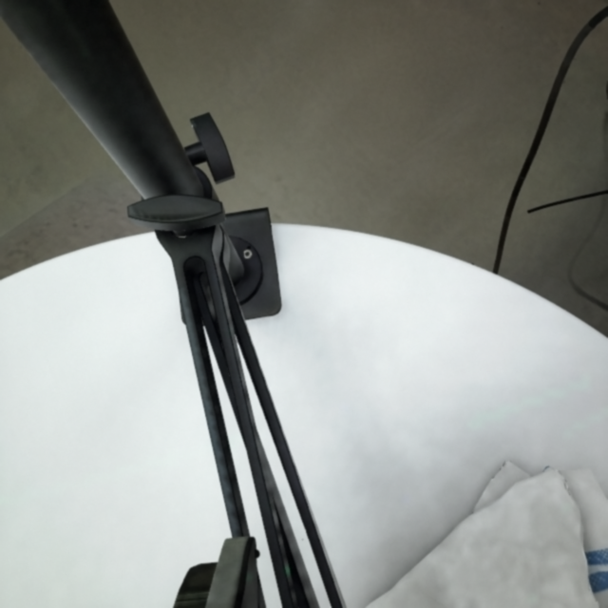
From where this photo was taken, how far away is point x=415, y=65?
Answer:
about 1.31 m
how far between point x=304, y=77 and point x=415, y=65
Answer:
about 0.21 m
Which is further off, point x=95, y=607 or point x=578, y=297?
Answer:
point x=578, y=297
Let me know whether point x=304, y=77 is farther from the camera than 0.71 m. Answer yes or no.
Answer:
yes
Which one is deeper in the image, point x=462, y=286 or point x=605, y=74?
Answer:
point x=605, y=74
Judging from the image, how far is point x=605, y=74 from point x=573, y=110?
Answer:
about 0.10 m
